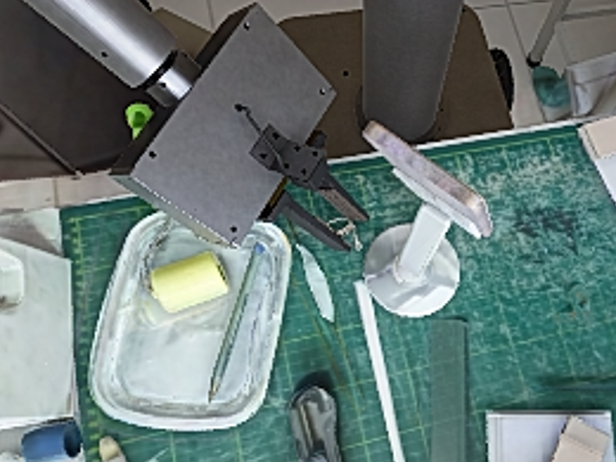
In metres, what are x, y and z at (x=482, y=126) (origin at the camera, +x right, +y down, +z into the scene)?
(0.397, -0.224, 1.093)

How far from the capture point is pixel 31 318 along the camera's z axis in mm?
441

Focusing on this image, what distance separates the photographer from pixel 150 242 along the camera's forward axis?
1.625ft

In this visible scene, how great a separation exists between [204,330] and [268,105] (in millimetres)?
198

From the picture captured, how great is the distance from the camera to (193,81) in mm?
372

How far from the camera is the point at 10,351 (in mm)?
415

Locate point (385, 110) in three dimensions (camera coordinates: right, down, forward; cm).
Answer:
(16.7, -22.4, 100.6)

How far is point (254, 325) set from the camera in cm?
45.9

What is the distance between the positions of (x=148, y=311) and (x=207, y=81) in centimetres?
20.8

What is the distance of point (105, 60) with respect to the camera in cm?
35.9

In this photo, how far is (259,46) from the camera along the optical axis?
0.390m

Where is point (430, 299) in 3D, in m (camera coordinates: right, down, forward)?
(0.116, 0.065, 0.448)

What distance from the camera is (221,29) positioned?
16.15 inches

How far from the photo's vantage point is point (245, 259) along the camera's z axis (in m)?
0.485
